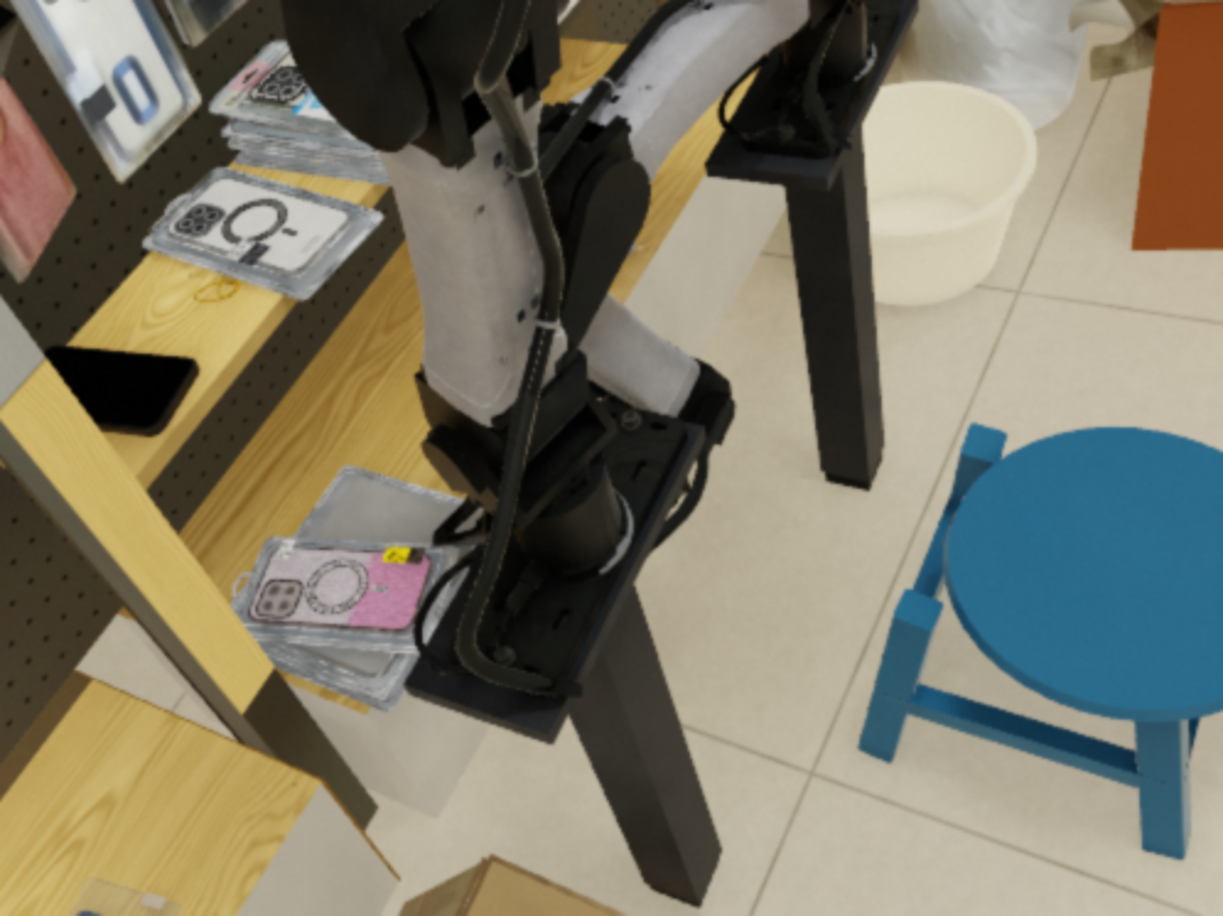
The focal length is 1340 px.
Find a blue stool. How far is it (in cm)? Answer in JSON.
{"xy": [1057, 561], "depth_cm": 103.4}
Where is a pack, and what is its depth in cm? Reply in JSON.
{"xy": [372, 681], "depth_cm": 109.5}
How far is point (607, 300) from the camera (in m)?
0.881
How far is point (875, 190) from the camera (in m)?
1.621
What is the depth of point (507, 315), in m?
0.619
